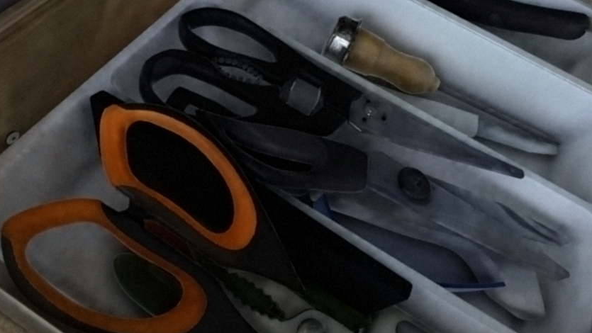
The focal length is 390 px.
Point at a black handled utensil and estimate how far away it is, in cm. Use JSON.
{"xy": [461, 3], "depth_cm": 32.5}
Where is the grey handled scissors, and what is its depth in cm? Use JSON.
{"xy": [425, 194], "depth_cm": 19.6}
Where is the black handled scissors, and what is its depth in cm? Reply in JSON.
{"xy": [202, 53], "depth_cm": 21.6}
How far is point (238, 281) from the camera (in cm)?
19.6
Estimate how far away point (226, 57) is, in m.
0.218
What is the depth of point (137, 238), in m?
0.151
